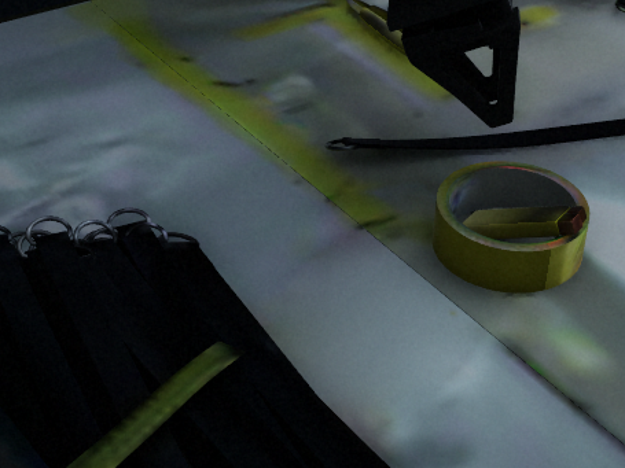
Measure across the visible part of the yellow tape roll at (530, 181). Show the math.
Actual span ≈ 8.9 cm
Opposite edges: (434, 214), (584, 239)
Span in pixels = √((584 - 434)² + (239 - 214)²) = 152 px
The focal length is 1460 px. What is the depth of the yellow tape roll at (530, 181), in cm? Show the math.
Distance from the camera = focal length · actual span / span in pixels = 1460 · 8.9 / 152 = 85.5 cm
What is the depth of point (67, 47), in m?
1.017
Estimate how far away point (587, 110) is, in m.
1.024
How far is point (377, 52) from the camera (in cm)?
105.9
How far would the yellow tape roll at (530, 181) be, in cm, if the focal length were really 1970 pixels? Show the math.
Distance from the camera = focal length · actual span / span in pixels = 1970 · 8.9 / 152 = 115.3 cm
